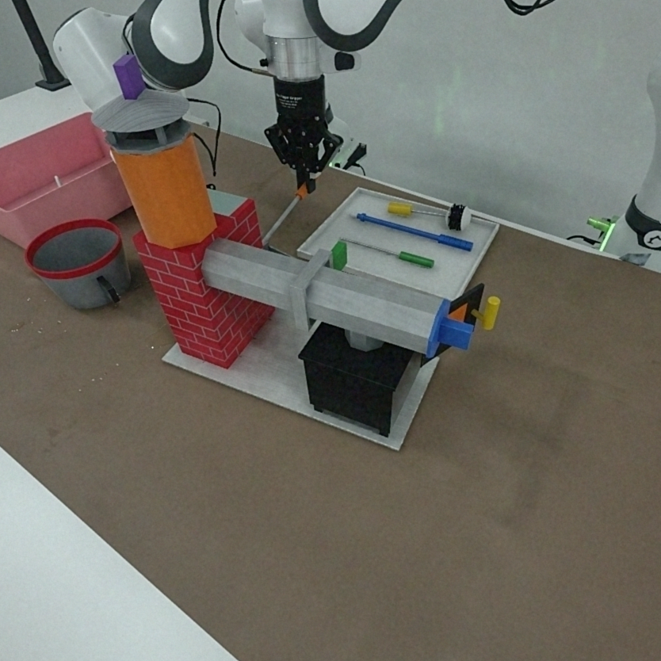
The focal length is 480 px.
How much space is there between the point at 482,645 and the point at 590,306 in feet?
1.708

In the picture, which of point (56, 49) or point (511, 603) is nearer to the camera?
point (511, 603)

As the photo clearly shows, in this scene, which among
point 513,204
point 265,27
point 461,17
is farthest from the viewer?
point 513,204

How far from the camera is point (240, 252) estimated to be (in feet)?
1.825

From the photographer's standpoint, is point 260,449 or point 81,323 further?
point 81,323

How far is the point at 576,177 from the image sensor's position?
132.5 cm

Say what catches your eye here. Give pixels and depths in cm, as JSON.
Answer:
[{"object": "plug", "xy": [443, 326], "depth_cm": 48.4}, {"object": "bucket", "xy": [84, 269], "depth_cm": 73.3}, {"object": "toy furnace", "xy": [241, 326], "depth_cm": 68.4}, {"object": "long blue rod", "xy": [465, 246], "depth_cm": 83.3}, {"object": "brush", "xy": [461, 217], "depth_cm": 86.3}, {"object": "lid", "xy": [157, 123], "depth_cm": 45.7}]

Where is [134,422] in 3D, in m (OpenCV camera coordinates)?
(-0.256, 0.122, 0.638)

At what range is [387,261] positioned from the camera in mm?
835

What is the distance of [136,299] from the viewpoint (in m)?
0.808

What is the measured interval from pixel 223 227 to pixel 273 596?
1.346ft

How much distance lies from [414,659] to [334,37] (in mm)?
659

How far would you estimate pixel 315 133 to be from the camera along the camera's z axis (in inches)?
29.36

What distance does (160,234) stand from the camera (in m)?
0.539

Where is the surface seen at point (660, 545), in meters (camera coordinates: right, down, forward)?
(0.353, 0.230, 0.488)

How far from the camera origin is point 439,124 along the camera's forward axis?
148.6 cm

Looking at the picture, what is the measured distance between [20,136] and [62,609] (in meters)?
1.184

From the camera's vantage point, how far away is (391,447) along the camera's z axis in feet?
1.911
